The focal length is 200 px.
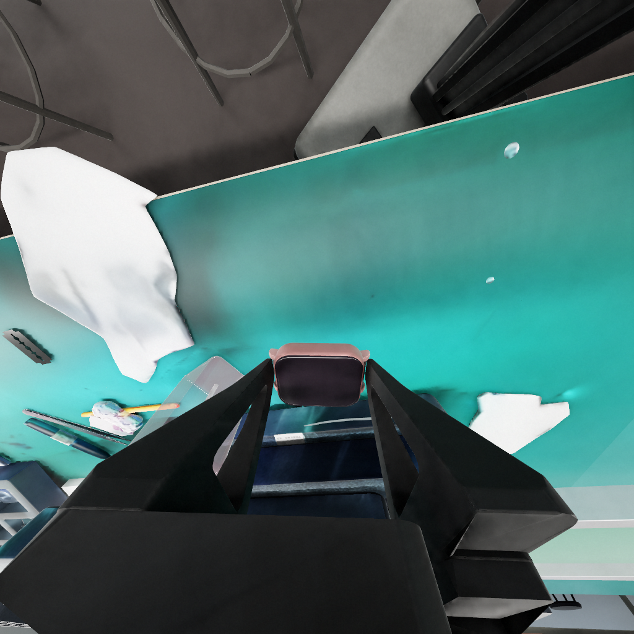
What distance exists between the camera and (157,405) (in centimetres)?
24.2

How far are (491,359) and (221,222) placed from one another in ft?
0.867

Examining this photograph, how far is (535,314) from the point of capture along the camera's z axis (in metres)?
0.169

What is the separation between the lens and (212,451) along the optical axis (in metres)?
0.058

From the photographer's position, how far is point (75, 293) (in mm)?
168

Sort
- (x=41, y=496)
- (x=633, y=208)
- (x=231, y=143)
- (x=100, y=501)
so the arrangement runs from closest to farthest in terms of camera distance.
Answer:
(x=100, y=501) < (x=633, y=208) < (x=41, y=496) < (x=231, y=143)

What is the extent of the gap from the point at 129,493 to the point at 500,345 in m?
0.254

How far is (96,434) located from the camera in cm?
27.4

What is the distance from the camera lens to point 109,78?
0.636 meters

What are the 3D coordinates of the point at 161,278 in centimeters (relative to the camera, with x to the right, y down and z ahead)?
(-12.3, -3.0, 16.0)

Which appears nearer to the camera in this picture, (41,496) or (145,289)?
(145,289)

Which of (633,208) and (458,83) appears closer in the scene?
(633,208)

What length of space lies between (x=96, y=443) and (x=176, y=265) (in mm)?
342

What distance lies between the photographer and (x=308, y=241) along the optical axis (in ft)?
0.479

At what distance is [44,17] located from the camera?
579 mm

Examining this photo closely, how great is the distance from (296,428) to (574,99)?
29.5cm

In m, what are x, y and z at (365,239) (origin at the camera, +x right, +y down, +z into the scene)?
(0.035, -0.056, 0.144)
